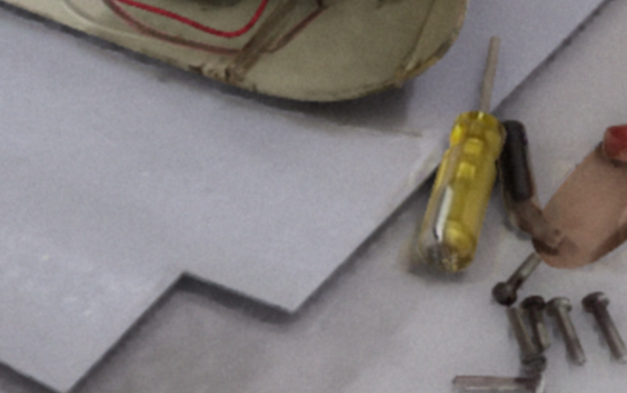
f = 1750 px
What's the z-distance of the small yellow handled screwdriver at [456, 187] from the camera in inches?
18.7
Could you estimate how far the screw at [574, 348] is from the camera in inches?
17.8
depth of point [279, 94]
Give it in inches.
20.0
Under 37in from the camera, point [237, 189]?
yes
Give an estimate of the distance between the screw at [574, 348] and the small yellow handled screwdriver at [456, 187]. Give it in inches.
2.1
Camera distance of point [544, 184] in inches?
19.7
Distance from camera to point [422, 254]: does it exceed 40in?
no
Depth estimate for point [385, 165], please. Give it in inches.
19.5
